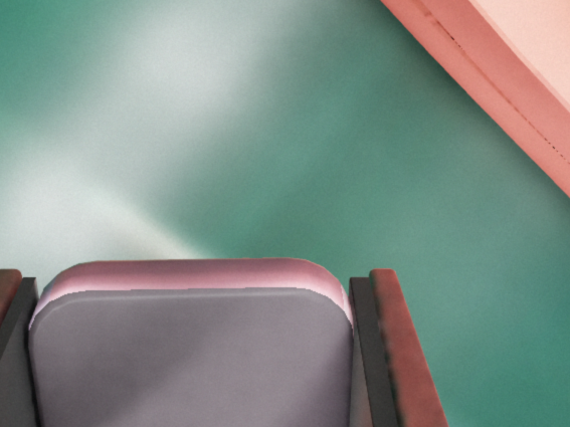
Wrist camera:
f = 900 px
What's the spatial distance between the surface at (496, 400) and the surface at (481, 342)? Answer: Around 1.9cm, point to point.
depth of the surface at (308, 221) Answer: It's about 26.0cm away.
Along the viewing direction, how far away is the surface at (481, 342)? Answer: About 27.3cm.
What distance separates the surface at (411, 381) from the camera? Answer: It's roughly 11.5cm from the lens.
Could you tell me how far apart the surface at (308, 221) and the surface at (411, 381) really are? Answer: The distance is about 14.7cm.
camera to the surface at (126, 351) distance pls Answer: Estimated at 13.0cm.
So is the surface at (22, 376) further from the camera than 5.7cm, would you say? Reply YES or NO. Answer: YES.
